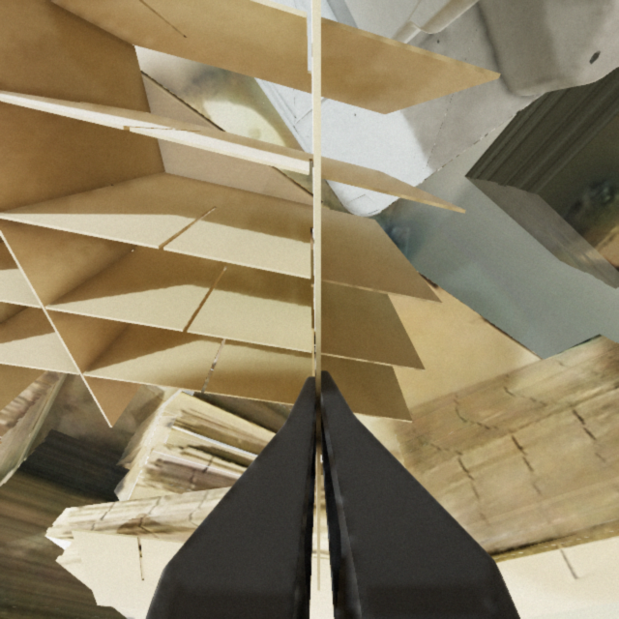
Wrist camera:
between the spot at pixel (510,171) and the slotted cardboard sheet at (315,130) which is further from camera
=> The spot at pixel (510,171).
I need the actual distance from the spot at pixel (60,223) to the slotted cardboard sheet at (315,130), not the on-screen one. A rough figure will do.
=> Roughly 0.16 meters.
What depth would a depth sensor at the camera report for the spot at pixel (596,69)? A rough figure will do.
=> Roughly 0.31 meters.
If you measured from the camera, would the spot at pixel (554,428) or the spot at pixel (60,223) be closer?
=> The spot at pixel (60,223).
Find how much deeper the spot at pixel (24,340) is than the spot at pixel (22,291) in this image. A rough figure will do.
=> Roughly 0.03 meters.
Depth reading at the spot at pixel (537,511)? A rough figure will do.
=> Roughly 0.33 meters.
